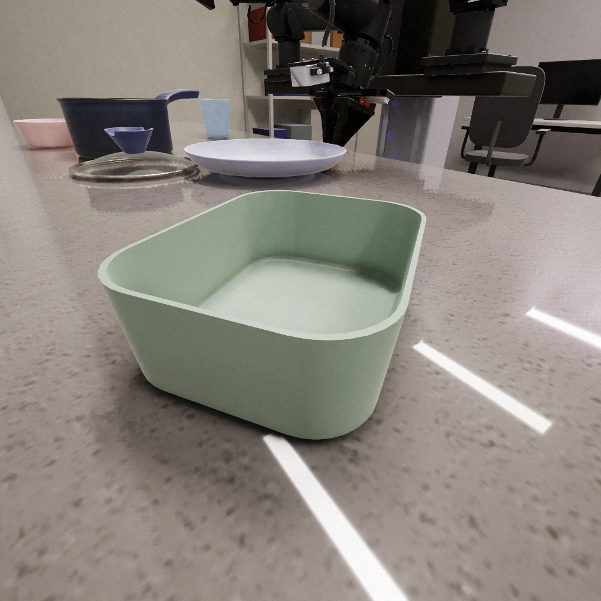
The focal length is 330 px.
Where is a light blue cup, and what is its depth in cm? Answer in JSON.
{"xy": [220, 118], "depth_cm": 82.4}
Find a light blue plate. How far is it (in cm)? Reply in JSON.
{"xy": [273, 162], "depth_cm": 37.7}
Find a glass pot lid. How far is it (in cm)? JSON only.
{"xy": [149, 168], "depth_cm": 42.8}
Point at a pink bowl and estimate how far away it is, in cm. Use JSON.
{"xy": [42, 131], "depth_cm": 61.4}
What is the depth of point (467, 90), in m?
0.58
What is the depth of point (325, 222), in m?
0.20
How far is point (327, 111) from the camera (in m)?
0.51
